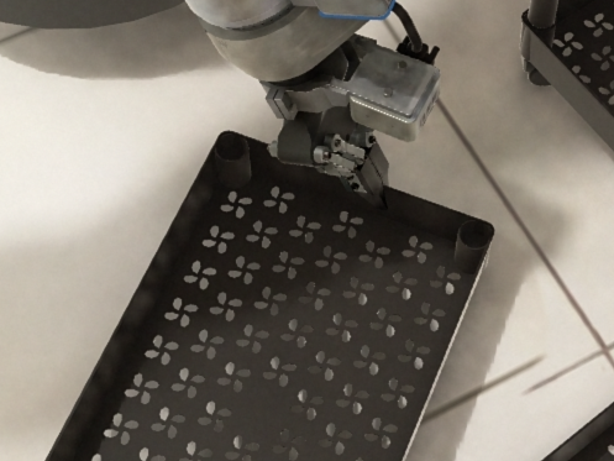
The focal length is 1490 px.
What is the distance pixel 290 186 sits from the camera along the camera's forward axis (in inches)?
39.66

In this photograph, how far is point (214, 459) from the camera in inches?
36.14

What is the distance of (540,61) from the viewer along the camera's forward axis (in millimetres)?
1018

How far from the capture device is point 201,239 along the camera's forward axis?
3.247 feet

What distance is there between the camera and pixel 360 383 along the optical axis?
3.080ft

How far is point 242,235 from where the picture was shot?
99.0cm

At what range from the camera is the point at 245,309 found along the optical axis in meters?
0.965

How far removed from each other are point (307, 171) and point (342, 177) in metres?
0.044

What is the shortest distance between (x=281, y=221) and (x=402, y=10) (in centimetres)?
20.5

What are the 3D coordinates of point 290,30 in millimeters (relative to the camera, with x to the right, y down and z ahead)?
(-9, -109, 809)

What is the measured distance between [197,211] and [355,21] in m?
0.212

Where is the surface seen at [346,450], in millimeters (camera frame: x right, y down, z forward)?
(24, 135, 918)

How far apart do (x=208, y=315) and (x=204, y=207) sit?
0.260ft

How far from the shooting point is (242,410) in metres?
0.932
